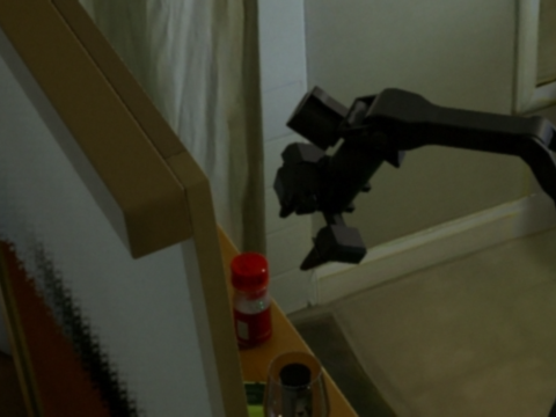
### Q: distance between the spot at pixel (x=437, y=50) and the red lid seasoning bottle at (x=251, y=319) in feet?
4.4

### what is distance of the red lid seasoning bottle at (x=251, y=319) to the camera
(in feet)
10.1

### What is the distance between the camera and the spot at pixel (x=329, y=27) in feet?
13.6

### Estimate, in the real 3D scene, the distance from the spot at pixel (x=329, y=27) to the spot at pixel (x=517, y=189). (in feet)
2.2

